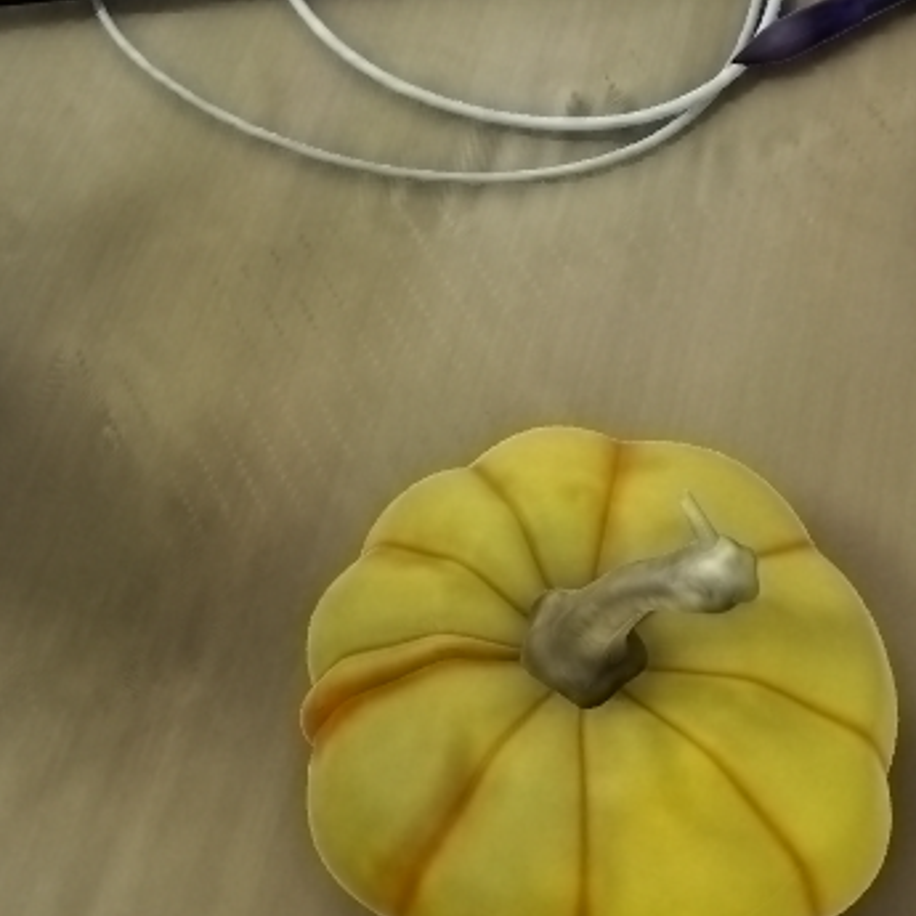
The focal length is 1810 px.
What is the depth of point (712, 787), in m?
0.344
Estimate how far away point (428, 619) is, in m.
0.367
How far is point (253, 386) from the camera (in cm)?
48.7
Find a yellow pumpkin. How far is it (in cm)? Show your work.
Position in the image: (657, 699)
Edge pixels: (308, 693), (894, 750)
Size in the image = sqrt((894 - 308)**2 + (750 - 693)**2) = 589 px
Real size ~ 11.9 cm
Depth = focal length * real size / size in the image = 1810 * 11.9 / 589 = 36.6 cm
